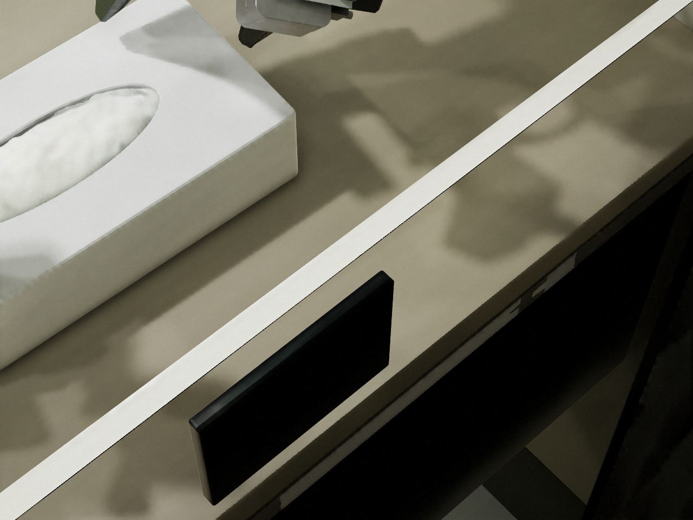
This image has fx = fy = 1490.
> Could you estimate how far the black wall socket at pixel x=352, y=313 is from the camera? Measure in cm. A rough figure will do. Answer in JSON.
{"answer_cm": 71}
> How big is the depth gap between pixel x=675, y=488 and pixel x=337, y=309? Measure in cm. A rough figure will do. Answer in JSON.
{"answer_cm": 65}
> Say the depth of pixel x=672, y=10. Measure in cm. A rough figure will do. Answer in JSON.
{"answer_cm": 72}
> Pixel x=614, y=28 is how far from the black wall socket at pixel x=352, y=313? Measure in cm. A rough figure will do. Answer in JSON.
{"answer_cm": 34}
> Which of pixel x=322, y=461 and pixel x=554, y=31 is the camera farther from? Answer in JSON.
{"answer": "pixel x=554, y=31"}
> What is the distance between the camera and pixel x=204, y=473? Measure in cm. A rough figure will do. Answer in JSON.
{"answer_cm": 72}
